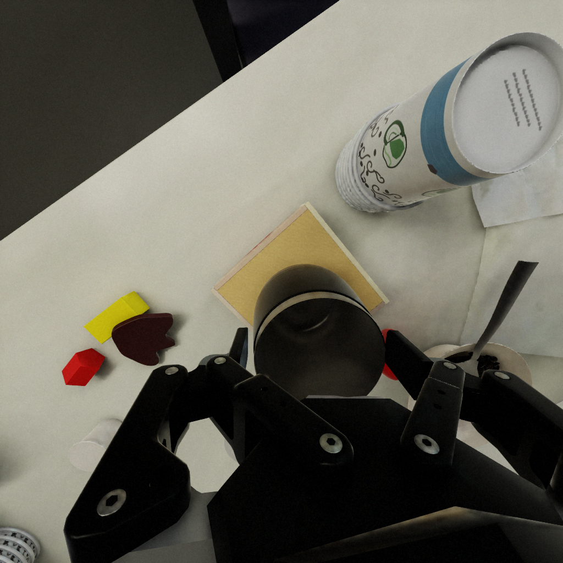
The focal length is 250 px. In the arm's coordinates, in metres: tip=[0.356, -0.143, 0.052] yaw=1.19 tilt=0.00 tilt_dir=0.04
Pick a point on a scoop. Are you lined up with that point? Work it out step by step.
Scoop: pixel (503, 307)
Where the gripper would land: (301, 296)
Offset right in the picture ≈ 0.205 m
Offset up in the picture ≈ -0.003 m
Picture right, in the arm's axes = (cos(yaw), sin(yaw)) = (cos(1.19), sin(1.19)) = (0.372, 0.928)
Picture up, in the arm's axes = (-sin(yaw), cos(yaw)) = (-0.928, 0.372)
Move = offset right × picture right + offset up × picture up = 0.205 × (0.372, 0.928) + (-0.003) × (-0.928, 0.372) = (0.079, 0.189) m
Target = tip + move = (0.356, -0.143) + (0.079, 0.189) = (0.435, 0.046) m
Distance to move = √(0.079² + 0.189²) = 0.205 m
Lined up (within 0.02 m)? 0.205 ≥ 0.02, so no
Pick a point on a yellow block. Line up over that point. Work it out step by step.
Yellow block: pixel (131, 307)
Where the gripper would land: (301, 296)
Offset right in the picture ≈ -0.190 m
Offset up in the picture ≈ -0.032 m
Picture right, in the arm's axes = (cos(yaw), sin(yaw)) = (cos(1.19), sin(1.19)) = (0.372, 0.928)
Picture up, in the arm's axes = (-sin(yaw), cos(yaw)) = (-0.928, 0.372)
Move = offset right × picture right + offset up × picture up = -0.190 × (0.372, 0.928) + (-0.032) × (-0.928, 0.372) = (-0.041, -0.188) m
Target = tip + move = (0.356, -0.143) + (-0.041, -0.188) = (0.315, -0.331) m
Distance to move = √((-0.041)² + (-0.188)²) = 0.192 m
Lined up before moving (within 0.02 m)? 0.192 ≥ 0.02, so no
